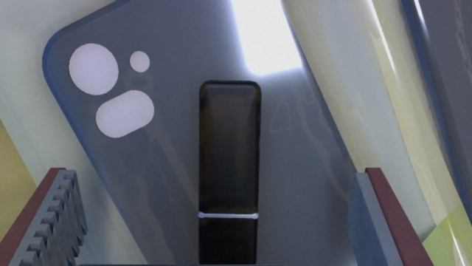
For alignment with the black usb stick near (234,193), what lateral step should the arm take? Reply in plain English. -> Maybe 0.5 centimeters to the right.
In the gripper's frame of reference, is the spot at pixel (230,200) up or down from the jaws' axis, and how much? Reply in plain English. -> The spot at pixel (230,200) is 1.1 centimeters down.
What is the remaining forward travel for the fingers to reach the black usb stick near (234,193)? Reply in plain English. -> 1.4 centimeters from the fingertips.
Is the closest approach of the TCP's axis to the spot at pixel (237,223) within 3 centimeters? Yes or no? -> yes
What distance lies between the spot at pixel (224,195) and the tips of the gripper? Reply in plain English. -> 1.7 centimeters.
